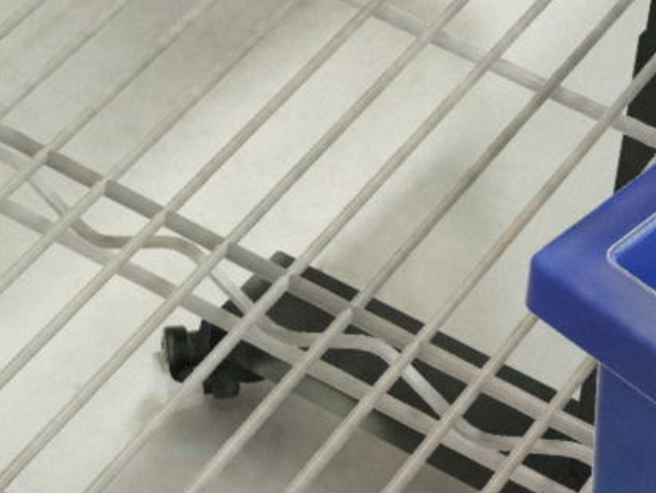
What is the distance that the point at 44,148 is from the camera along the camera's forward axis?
73.2 cm

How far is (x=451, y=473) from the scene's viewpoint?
4.881 feet

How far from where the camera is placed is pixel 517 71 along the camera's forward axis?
2.524ft

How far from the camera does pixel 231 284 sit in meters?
0.72

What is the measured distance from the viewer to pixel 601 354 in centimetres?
52.3

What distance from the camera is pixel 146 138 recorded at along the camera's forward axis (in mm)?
737

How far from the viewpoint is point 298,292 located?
2.306 ft
